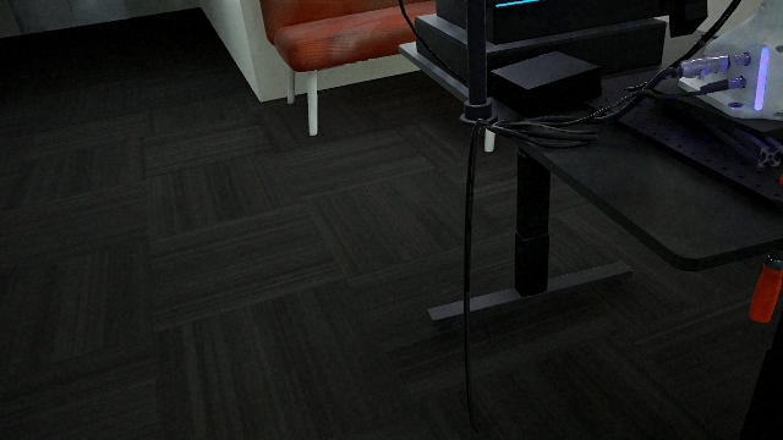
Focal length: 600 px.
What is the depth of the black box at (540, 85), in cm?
94.4
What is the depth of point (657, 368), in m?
1.530
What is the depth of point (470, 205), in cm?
100.3
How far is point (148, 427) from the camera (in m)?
1.513
